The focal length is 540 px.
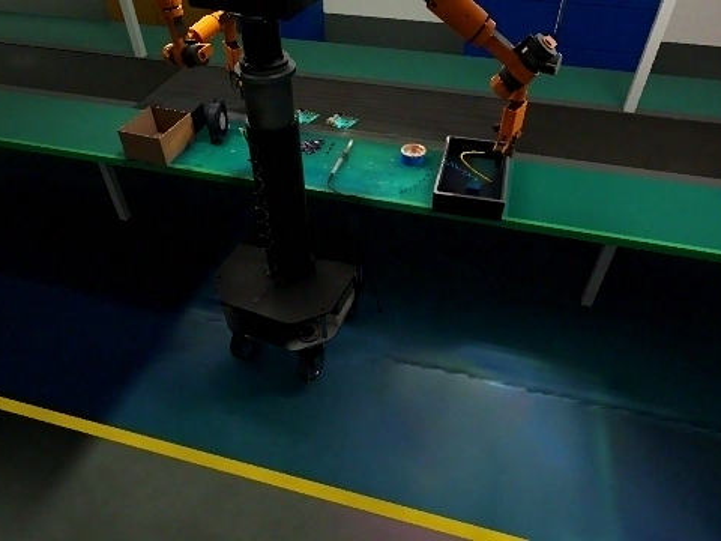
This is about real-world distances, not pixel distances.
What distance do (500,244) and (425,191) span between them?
94.4 centimetres

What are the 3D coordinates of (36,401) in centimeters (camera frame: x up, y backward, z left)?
(-49.2, -199.1, 121.2)

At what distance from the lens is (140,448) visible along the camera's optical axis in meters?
1.855

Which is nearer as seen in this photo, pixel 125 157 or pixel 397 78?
pixel 125 157

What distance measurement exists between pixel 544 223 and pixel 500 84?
24.63 inches

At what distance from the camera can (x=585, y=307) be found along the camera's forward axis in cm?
233.3

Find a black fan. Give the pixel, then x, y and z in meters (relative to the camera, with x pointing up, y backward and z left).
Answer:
(218,126), at (0.547, -2.038, 0.542)

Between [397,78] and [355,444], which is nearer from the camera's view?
[355,444]

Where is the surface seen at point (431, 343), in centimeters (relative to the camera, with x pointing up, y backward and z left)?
(-29.7, -219.0, -29.0)

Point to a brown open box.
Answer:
(158,154)

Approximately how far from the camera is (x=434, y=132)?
2.125 m

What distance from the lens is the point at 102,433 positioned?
74.65 inches

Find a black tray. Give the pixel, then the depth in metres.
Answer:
[473,157], 1.974 metres

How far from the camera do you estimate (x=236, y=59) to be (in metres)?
1.880

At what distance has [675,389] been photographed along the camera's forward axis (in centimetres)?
202.8

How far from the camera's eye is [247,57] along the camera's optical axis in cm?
137.2

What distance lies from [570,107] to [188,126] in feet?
5.113

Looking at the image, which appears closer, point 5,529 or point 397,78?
point 5,529

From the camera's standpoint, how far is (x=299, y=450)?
1851mm

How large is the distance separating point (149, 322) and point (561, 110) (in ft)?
6.407
